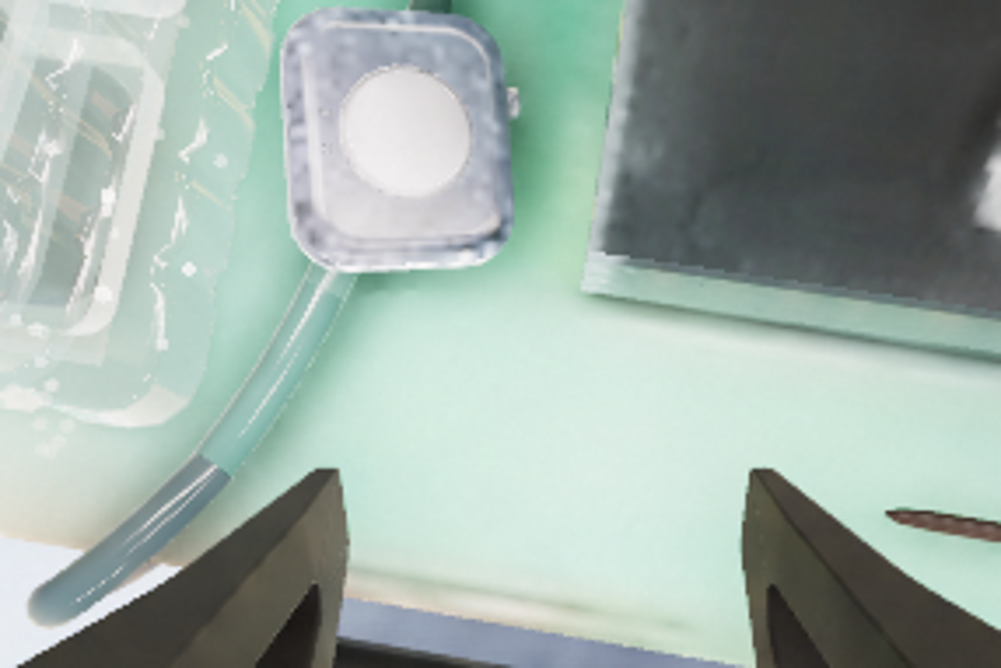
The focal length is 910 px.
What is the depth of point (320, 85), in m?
0.148
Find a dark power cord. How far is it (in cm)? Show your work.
Location: (253, 396)
Opposite edges: (52, 629), (356, 273)
Span in the image = √((356 - 52)² + (629 - 273)²) = 468 px
Real span ≈ 7.4 cm
Depth = focal length · real span / span in the image = 910 · 7.4 / 468 = 14.4 cm
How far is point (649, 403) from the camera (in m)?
0.164
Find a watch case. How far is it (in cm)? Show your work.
Location: (428, 134)
Opposite edges: (400, 11), (400, 269)
Span in the image = 269 - 11 = 258 px
Real span ≈ 4.4 cm
Depth = focal length · real span / span in the image = 910 · 4.4 / 258 = 15.5 cm
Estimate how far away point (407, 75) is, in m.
0.152
